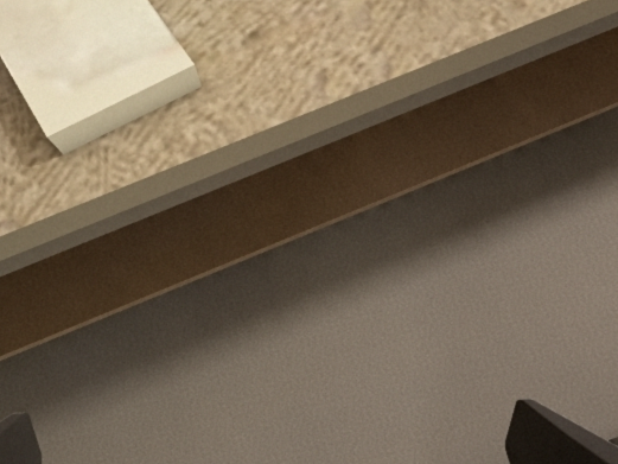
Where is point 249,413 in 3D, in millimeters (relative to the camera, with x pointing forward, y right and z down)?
(981, -115, 350)

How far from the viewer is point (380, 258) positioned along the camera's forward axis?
108.7 cm

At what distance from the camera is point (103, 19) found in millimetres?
313

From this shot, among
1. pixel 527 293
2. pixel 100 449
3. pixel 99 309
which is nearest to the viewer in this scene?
pixel 99 309

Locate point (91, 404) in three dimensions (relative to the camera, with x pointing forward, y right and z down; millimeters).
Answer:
(986, -428, 340)

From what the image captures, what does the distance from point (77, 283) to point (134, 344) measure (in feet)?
0.77

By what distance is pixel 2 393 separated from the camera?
0.99 meters

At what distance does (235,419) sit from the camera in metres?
0.98

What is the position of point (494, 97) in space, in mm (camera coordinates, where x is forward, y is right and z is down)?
(956, 317, -228)

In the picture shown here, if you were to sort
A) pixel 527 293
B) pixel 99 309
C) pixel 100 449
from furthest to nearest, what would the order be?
pixel 527 293 → pixel 100 449 → pixel 99 309

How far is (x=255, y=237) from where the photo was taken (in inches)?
34.27

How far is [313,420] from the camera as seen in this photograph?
977mm

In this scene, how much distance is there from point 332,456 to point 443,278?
1.341ft

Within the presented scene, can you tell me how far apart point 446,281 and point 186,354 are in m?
0.54

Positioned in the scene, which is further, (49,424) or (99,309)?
(49,424)

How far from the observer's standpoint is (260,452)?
37.67 inches

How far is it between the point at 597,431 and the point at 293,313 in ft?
1.95

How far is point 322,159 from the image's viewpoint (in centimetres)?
91.9

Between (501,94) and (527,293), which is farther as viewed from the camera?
(527,293)

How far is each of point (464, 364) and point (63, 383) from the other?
78.7 centimetres

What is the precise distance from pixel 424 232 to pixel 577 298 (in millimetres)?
317

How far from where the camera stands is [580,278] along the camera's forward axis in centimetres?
107.1
